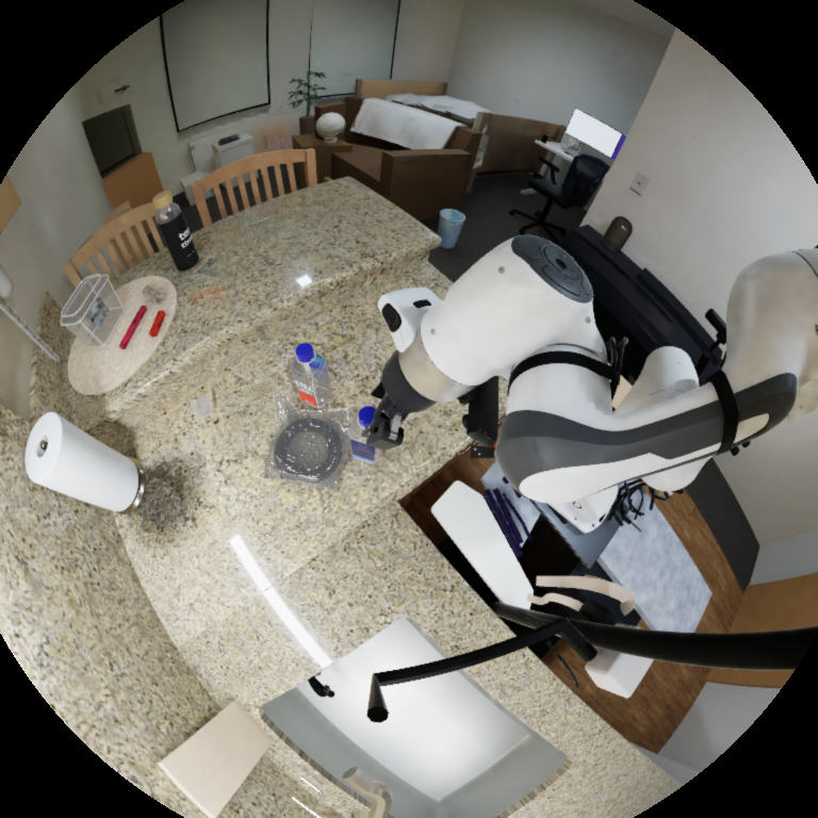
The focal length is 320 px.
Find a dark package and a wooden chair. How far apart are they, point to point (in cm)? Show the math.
Dark package: pixel (324, 442), depth ≈ 61.0 cm
Wooden chair: pixel (311, 178), depth ≈ 102.0 cm
Offset in the image plane ≈ 101.9 cm
Depth offset = 102.0 − 61.0 = 41.0 cm
Straight-line distance = √(offset in the image plane² + depth offset²) = √(101.9² + 41.0²) = 109.8 cm
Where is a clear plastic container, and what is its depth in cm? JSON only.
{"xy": [90, 314], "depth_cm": 45.6}
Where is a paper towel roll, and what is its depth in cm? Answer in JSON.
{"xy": [92, 465], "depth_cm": 37.2}
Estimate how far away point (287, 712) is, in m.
0.458
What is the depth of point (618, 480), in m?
0.201
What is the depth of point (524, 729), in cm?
54.9
